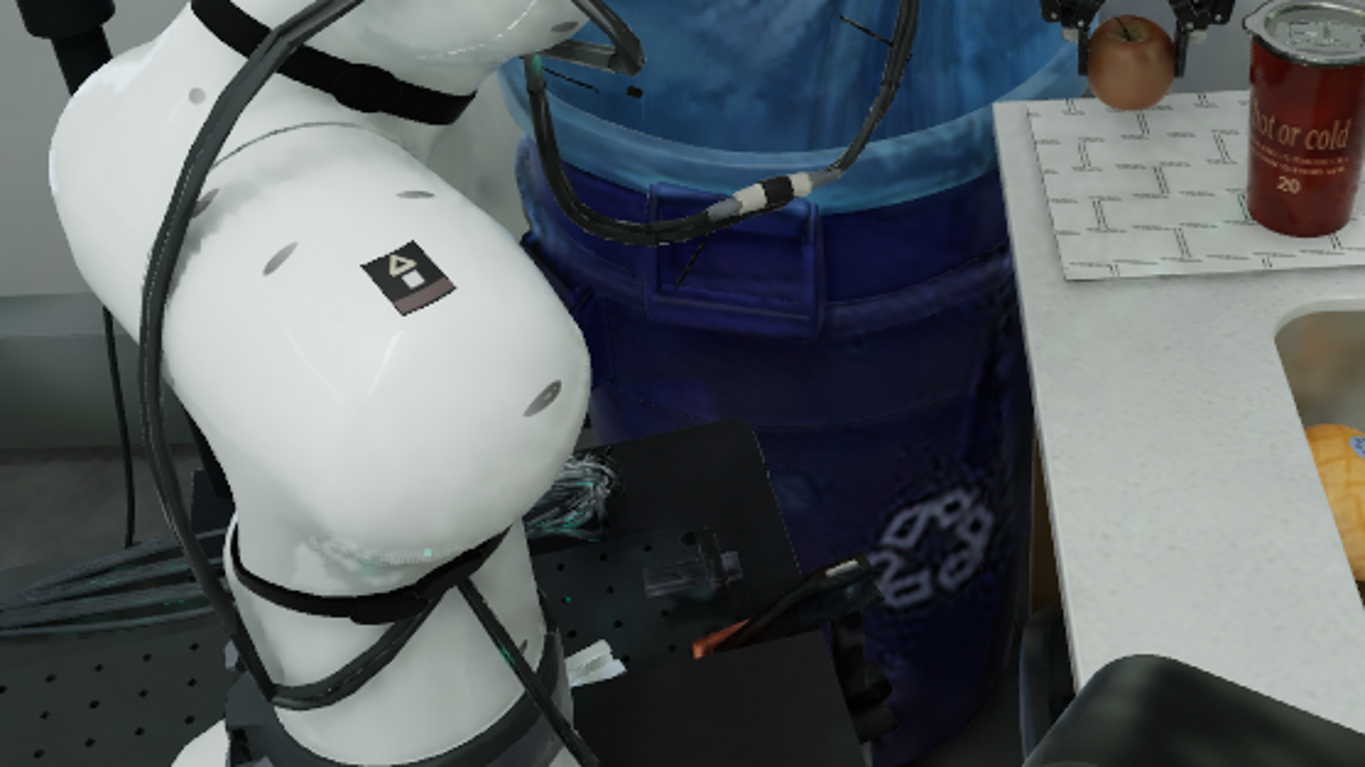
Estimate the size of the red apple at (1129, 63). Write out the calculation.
True size ~ 7.0 cm
Endpoints: (1129, 15), (1129, 112)
Size in the image = 112 - 15 = 97 px
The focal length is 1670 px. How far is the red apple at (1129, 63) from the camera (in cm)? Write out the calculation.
Depth = focal length * true size / size in the image = 1670 * 7.0 / 97 = 120.5 cm
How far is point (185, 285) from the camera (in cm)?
51.2
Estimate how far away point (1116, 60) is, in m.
1.147
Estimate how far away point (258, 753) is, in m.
0.661
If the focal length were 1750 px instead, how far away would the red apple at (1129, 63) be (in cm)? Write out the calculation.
Depth = focal length * true size / size in the image = 1750 * 7.0 / 97 = 126.3 cm
